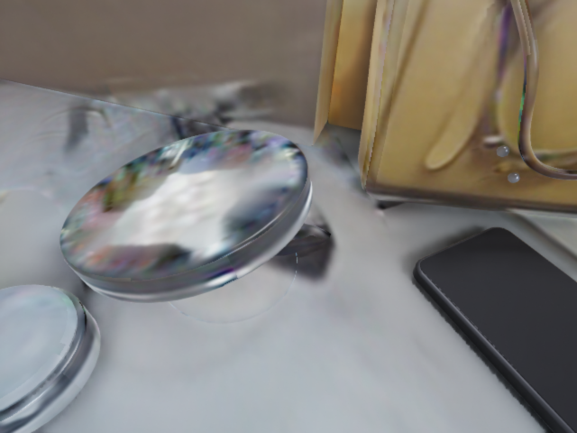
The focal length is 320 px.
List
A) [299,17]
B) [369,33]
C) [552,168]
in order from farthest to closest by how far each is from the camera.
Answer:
1. [369,33]
2. [299,17]
3. [552,168]

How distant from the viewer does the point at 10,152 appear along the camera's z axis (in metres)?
0.26

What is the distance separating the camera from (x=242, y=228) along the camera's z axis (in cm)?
12.1

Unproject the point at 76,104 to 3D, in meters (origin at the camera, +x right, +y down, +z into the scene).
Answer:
(-0.211, -0.112, 0.322)

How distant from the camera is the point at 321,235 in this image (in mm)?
196

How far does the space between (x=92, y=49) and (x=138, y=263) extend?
10.54 inches

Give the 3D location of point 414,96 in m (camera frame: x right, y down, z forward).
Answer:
(0.066, -0.062, 0.169)

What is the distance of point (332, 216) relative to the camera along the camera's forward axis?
0.22 meters

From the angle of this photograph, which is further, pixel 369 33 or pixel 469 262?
pixel 369 33

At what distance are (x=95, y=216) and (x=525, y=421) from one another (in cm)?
20.5

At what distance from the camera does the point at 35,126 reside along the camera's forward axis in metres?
0.29

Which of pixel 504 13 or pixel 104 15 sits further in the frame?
pixel 104 15

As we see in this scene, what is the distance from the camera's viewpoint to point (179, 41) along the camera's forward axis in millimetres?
255

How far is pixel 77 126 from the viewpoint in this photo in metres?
0.29

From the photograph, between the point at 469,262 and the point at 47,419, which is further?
the point at 469,262

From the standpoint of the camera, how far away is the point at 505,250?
190 mm

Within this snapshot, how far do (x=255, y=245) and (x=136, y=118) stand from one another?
25.1 cm

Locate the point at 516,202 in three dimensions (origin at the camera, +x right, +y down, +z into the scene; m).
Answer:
(0.148, -0.009, 0.211)

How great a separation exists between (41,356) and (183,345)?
2.13 inches

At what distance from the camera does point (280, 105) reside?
10.35 inches

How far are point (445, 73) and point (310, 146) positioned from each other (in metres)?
0.14

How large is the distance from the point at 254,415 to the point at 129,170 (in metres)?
0.14

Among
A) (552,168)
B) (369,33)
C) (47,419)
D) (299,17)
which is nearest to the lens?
(47,419)
